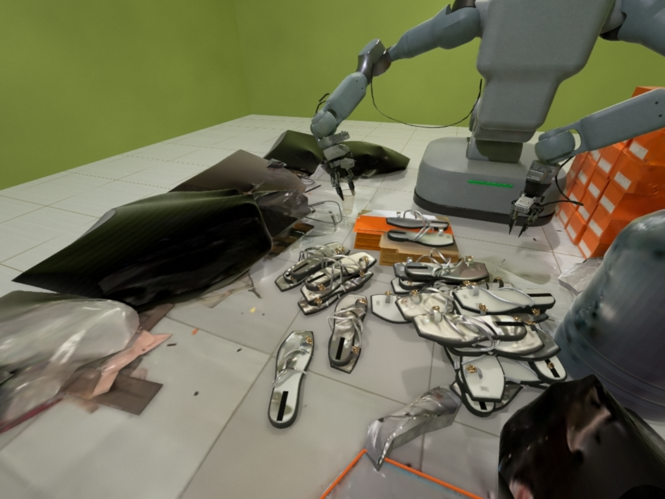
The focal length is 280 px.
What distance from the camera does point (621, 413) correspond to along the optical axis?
47.2 centimetres

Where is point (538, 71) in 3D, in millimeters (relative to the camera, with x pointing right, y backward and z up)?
(626, -862, 541)

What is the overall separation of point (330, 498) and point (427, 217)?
3.255ft

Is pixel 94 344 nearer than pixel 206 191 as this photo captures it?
Yes

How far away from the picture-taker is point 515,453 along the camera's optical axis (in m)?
0.50

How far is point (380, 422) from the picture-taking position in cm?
60.0

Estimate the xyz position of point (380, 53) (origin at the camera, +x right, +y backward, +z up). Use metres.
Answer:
(0.189, -1.109, 0.765)

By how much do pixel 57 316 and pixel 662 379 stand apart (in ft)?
4.51

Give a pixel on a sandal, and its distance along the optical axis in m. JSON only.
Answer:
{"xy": [496, 303], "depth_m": 0.732}

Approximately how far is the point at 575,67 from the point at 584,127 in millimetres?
204

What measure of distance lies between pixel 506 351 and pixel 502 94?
2.672 feet

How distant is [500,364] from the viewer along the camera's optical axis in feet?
2.13

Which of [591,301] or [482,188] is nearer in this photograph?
[591,301]

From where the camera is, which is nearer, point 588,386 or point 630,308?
point 588,386

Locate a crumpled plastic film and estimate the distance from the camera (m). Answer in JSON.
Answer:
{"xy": [431, 405], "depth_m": 0.616}

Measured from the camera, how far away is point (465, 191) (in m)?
1.17

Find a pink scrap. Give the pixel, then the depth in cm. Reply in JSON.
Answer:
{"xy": [117, 361], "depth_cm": 72.3}

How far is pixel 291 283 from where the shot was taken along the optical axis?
0.96 m

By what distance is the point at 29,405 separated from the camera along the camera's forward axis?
24.62 inches

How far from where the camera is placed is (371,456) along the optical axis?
549 mm

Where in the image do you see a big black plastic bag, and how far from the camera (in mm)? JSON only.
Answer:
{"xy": [134, 249], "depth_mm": 937}
